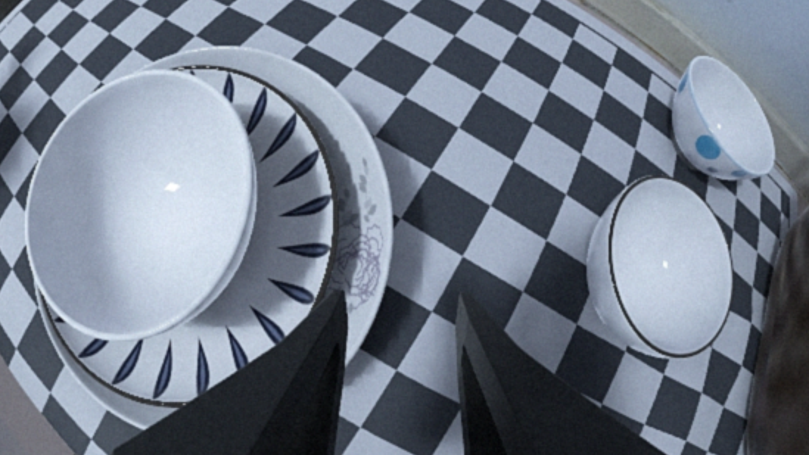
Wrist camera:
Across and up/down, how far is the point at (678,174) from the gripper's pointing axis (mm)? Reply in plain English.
The alignment correction needed for the point at (678,174) in the tool frame is 235 millimetres to the right and 42 millimetres down.

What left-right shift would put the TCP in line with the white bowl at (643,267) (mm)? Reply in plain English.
The side offset from the fingertips to the white bowl at (643,267) works out to 166 millimetres to the right.

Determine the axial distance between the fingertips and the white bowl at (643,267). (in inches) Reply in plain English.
In the gripper's forward direction, the gap from the tips to the white bowl at (643,267) measures 4.4 inches.

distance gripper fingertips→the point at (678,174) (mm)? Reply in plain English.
The distance from the fingertips to the point at (678,174) is 303 millimetres.

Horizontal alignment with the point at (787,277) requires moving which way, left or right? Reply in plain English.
Relative to my fingers, the point at (787,277) is on my right.

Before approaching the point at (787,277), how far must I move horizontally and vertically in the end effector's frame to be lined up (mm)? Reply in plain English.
To line the gripper up with the point at (787,277) in its own frame, it should move 332 millimetres to the right and 93 millimetres down.

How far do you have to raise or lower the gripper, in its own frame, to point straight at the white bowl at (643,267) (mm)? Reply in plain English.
For the arm to point straight at the white bowl at (643,267), its up/down shift in the tool frame is 81 millimetres down.

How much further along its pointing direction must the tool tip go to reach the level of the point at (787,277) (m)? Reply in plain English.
The approach-axis offset between the TCP and the point at (787,277) is 0.089 metres.

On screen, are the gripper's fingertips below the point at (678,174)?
Yes.

